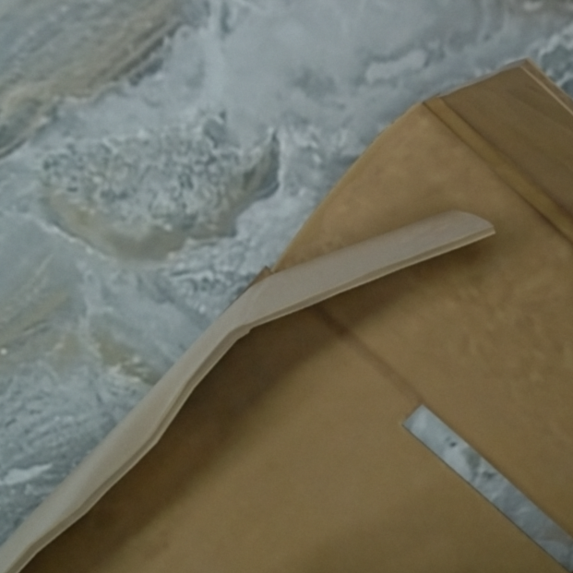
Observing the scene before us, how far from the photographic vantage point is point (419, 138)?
6.98 inches

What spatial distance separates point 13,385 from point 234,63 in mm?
90

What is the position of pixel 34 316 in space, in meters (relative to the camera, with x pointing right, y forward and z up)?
(-0.058, 0.190, -0.007)

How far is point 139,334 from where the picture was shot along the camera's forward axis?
19.2 centimetres

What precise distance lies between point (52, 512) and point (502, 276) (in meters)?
0.108

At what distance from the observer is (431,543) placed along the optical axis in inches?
7.98

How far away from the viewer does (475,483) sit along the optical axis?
20.1 cm

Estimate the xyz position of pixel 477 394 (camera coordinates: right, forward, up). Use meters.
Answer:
(0.044, 0.194, -0.025)

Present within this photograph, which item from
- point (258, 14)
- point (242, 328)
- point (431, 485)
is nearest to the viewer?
point (242, 328)

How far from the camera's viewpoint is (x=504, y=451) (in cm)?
19.7

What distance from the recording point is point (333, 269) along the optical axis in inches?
6.30

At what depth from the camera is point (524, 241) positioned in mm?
183

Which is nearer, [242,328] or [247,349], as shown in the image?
[242,328]

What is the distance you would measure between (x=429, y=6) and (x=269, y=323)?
7.7 centimetres

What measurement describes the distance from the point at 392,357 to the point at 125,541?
0.078m

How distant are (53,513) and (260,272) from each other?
6.6 cm

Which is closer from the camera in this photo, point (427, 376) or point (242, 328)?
point (242, 328)

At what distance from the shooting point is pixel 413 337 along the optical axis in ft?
0.623

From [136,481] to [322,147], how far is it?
9.0 centimetres

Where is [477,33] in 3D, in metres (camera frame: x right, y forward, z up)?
(0.041, 0.178, 0.055)

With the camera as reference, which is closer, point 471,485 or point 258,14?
point 258,14

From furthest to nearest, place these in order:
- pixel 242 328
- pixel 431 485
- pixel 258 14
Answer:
pixel 431 485
pixel 258 14
pixel 242 328

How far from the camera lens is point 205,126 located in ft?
0.596
